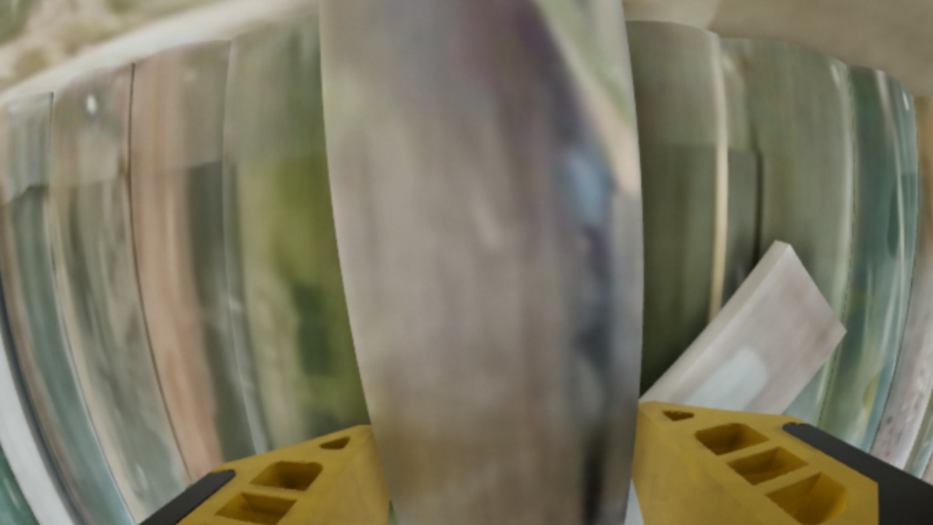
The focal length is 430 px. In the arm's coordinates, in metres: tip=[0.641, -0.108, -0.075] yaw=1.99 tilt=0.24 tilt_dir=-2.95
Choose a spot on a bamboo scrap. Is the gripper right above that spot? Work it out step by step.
Bamboo scrap: at (730, 354)
Spot straight below the gripper: (504, 420)
Error right in the picture ≈ 0.065 m
Error up in the picture ≈ 0.006 m
Picture right, in the arm's axes = (cos(yaw), sin(yaw)) = (cos(1.99), sin(1.99)) = (-0.407, 0.913)
Picture up, in the arm's axes = (-sin(yaw), cos(yaw)) = (-0.913, -0.407)
Move = error right × picture right + error up × picture up = 0.065 × (-0.407, 0.913) + 0.006 × (-0.913, -0.407) = (-0.032, 0.057) m
Target = tip + move = (0.641, -0.108) + (-0.032, 0.057) = (0.609, -0.051) m
Length of the move = √((-0.032)² + 0.057²) = 0.065 m
Lined up (within 0.02 m)? 0.065 ≥ 0.02, so no
